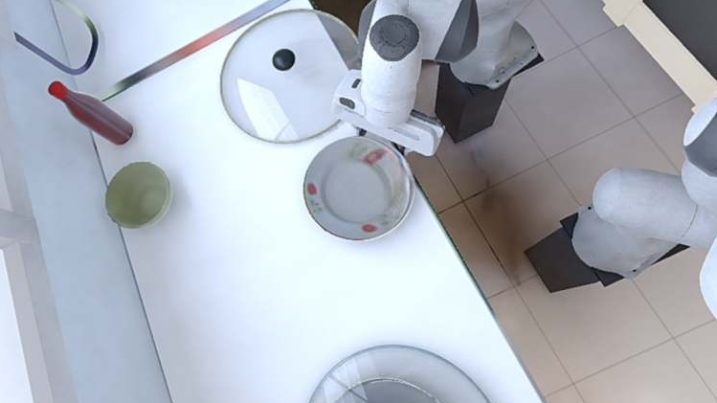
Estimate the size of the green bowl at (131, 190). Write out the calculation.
Actual size: about 14.1 cm
Edge pixels: (138, 161), (138, 228)
Apparent size = 228 - 161 = 67 px
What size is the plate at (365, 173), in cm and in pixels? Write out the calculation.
Actual size: about 20.3 cm
Edge pixels: (303, 188), (414, 188)
Apparent size = 414 - 303 = 111 px
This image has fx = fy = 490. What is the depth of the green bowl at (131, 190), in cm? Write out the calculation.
Depth = focal length * actual size / apparent size = 490 * 14.1 / 67 = 103.1 cm
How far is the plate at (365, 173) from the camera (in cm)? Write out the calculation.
Depth = focal length * actual size / apparent size = 490 * 20.3 / 111 = 89.6 cm
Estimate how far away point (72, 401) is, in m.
0.591
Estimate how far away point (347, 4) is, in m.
1.839
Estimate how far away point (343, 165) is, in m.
0.939
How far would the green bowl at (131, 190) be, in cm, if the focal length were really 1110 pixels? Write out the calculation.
Depth = focal length * actual size / apparent size = 1110 * 14.1 / 67 = 233.6 cm
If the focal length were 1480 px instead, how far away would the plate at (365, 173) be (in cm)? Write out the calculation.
Depth = focal length * actual size / apparent size = 1480 * 20.3 / 111 = 270.7 cm
